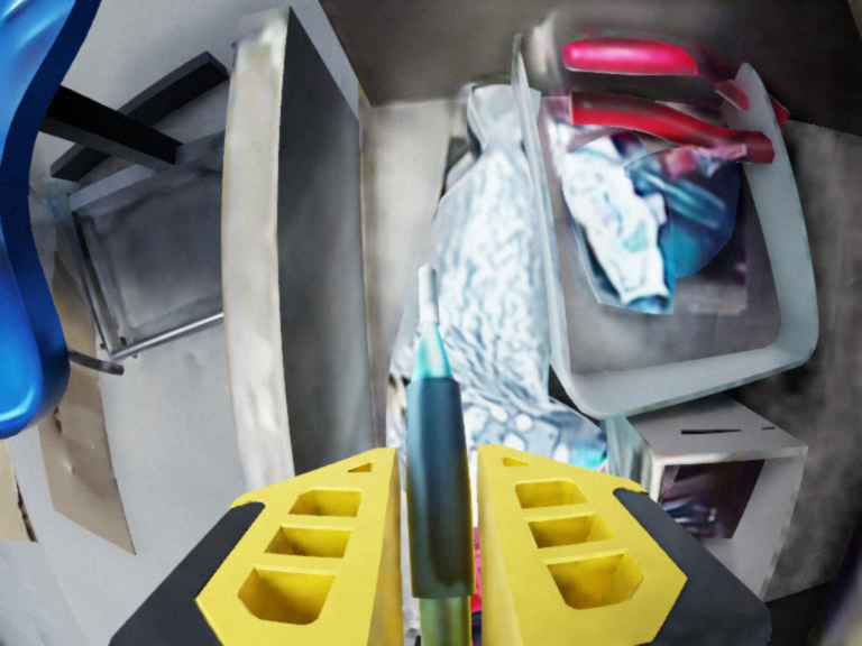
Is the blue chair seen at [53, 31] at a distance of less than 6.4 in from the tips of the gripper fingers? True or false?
False
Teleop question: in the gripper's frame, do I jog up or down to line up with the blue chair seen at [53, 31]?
up
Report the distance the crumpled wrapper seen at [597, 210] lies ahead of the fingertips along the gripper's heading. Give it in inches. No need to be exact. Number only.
5
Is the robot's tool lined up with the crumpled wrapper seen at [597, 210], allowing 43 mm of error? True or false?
False
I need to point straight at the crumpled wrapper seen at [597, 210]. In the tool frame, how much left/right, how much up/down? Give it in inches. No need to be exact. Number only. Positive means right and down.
[3, -1]
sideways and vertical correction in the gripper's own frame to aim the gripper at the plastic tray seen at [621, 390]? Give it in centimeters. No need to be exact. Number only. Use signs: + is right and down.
[9, 4]
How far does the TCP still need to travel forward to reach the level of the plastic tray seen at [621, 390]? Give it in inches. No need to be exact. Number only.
3
